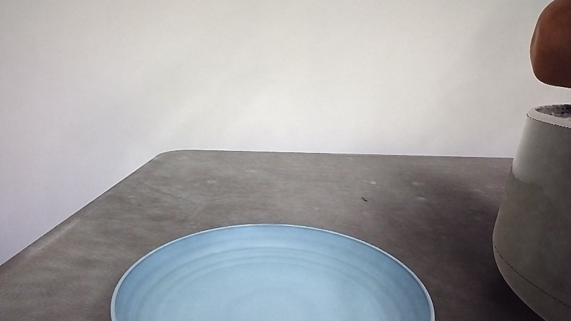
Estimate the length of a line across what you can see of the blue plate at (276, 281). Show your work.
True size: about 19.1 cm
Opposite edges: (110, 315), (434, 315)
Size in the image = 434 - 110 = 324 px
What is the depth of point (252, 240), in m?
0.35
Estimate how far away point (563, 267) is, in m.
0.23
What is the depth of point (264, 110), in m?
0.76
